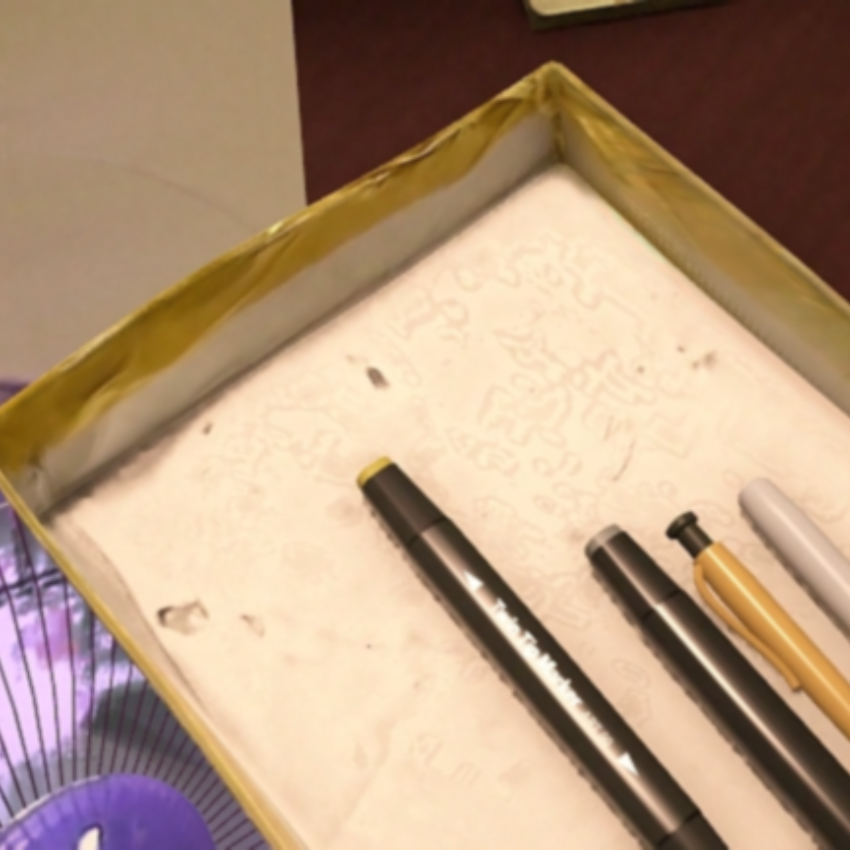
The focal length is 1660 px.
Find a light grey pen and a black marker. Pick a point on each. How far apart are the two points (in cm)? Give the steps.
Light grey pen: pixel (801, 547), depth ≈ 42.2 cm
Black marker: pixel (587, 719), depth ≈ 40.1 cm
Gap across the image ≈ 6.9 cm
Depth gap = 42.2 - 40.1 = 2.1 cm
Distance = sqrt(gap across the image^2 + depth gap^2) = sqrt(6.9^2 + 2.1^2) = 7.2 cm
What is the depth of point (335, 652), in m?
0.428
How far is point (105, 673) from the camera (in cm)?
80.7
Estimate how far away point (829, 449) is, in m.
0.445
